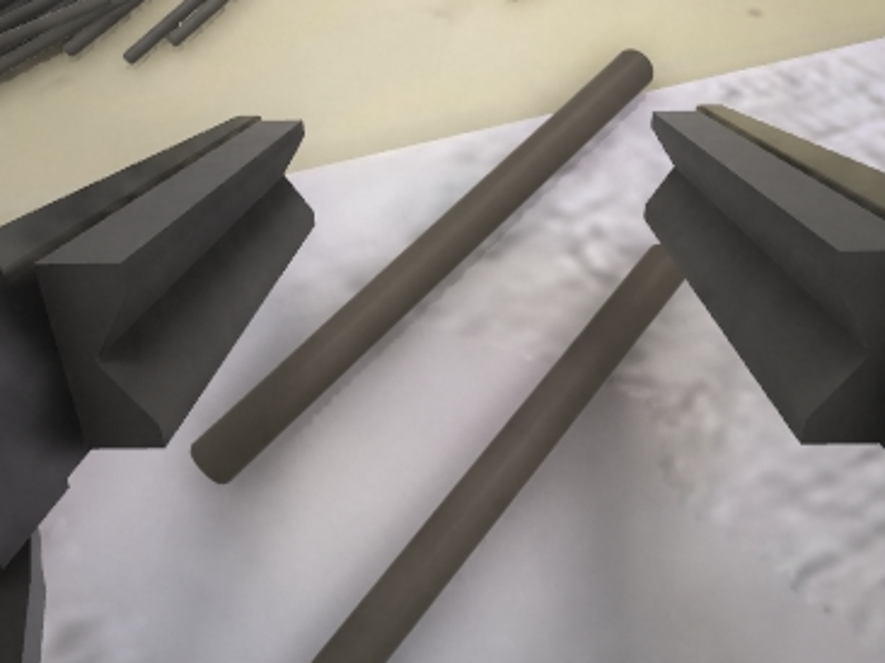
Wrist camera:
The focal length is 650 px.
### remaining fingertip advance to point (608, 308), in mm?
7 mm.

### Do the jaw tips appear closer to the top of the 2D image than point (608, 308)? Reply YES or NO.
YES.

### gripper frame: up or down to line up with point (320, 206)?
Down.

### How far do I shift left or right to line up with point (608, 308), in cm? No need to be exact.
Right by 3 cm.

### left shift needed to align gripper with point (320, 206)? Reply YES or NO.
YES.

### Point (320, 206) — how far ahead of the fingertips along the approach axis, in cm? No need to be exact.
3 cm.

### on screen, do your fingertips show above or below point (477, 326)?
Above.

